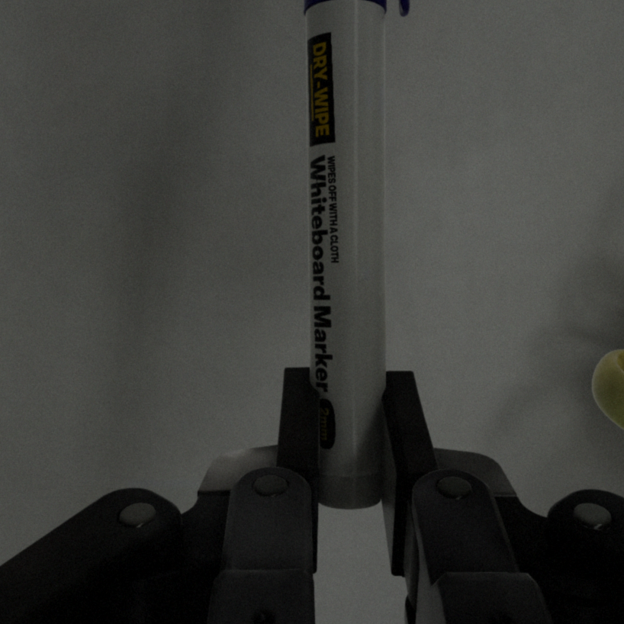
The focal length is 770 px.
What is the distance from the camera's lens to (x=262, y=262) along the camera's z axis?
29.5cm

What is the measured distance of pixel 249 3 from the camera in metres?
0.26

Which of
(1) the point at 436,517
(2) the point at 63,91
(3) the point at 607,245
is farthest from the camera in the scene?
(3) the point at 607,245

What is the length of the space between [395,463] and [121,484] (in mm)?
230

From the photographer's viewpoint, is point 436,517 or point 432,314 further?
point 432,314

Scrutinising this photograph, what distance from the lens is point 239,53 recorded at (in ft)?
0.88

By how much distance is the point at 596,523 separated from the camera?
0.344 feet

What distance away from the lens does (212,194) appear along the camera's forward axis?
286mm

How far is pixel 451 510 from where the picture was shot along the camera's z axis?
10.8cm

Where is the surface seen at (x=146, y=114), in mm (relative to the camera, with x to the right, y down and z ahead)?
(-59, -70, 276)

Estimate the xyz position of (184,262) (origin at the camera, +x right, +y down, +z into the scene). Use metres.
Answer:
(-0.049, -0.019, 0.295)

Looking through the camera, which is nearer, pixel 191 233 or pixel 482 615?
pixel 482 615

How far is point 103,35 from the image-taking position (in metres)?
0.27

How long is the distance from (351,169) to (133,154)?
0.16 meters

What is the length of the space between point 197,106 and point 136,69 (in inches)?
0.96

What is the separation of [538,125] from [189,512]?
216 millimetres

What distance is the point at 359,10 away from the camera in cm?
14.0

